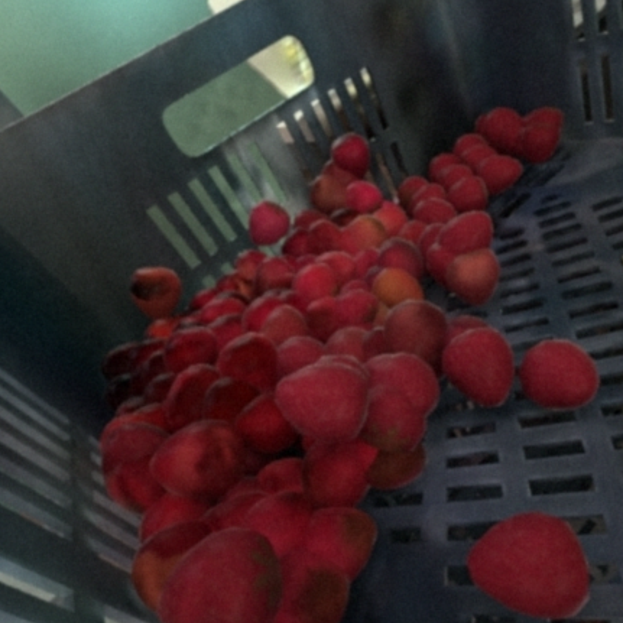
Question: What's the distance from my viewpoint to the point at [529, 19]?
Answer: 11 inches

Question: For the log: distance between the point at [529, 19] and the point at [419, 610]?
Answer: 14 inches

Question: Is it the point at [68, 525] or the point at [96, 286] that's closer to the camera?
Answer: The point at [68, 525]

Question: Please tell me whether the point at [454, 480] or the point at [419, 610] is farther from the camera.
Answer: The point at [454, 480]

